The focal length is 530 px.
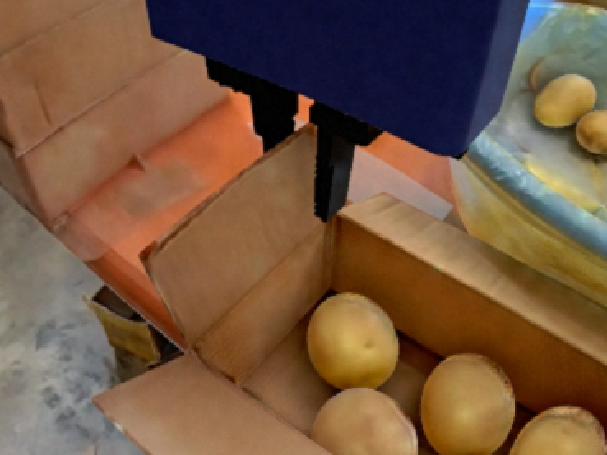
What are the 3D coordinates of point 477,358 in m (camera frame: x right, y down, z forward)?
(0.089, 0.066, 0.254)

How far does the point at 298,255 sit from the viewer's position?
27.0 centimetres

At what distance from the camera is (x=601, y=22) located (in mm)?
416

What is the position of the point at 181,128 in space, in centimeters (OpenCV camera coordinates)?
(-10.6, -8.6, 44.8)

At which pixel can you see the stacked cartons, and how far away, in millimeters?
(176,96), 424 millimeters

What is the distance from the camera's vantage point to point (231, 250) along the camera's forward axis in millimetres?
229

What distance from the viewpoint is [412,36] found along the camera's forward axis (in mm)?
141

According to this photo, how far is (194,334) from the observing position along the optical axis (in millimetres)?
224

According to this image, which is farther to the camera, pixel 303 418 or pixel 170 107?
pixel 170 107

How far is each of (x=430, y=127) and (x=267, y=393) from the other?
0.184 meters

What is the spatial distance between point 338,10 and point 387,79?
26 millimetres

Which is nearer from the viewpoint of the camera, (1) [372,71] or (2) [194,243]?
(1) [372,71]

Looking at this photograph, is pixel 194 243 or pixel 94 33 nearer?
pixel 194 243

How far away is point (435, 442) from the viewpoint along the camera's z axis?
0.775 feet

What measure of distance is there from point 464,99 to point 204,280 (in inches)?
5.12

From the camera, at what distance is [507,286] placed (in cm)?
25.6

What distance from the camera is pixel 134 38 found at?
14.20 inches

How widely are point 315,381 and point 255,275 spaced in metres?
0.080
